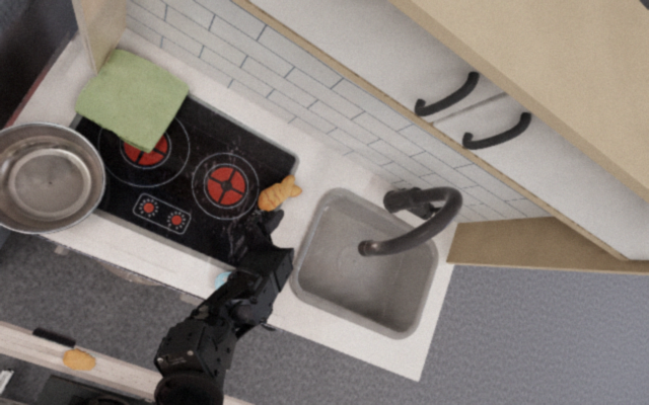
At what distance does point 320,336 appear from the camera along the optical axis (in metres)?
0.609

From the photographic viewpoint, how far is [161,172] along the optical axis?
1.755ft

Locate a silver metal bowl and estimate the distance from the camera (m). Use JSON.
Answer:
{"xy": [37, 189], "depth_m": 0.476}

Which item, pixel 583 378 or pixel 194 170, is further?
pixel 583 378

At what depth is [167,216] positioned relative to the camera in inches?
20.98

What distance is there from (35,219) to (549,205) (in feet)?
1.826

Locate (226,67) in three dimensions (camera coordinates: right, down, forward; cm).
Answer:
(-12.6, -17.5, 53.3)

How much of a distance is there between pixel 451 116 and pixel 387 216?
0.349 metres

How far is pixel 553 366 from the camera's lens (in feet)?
5.597

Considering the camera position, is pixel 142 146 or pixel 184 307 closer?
pixel 142 146

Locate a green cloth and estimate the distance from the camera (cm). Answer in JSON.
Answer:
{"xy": [142, 94], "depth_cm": 52.8}

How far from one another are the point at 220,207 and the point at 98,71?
220 mm

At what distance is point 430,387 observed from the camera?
1444mm

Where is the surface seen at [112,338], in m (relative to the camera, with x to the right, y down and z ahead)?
(-0.541, 0.348, 1.054)

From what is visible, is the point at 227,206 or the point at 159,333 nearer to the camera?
the point at 227,206

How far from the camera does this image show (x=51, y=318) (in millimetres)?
1004

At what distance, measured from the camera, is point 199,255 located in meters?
0.544

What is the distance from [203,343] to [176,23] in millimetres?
369

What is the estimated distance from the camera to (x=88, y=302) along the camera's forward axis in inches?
40.95
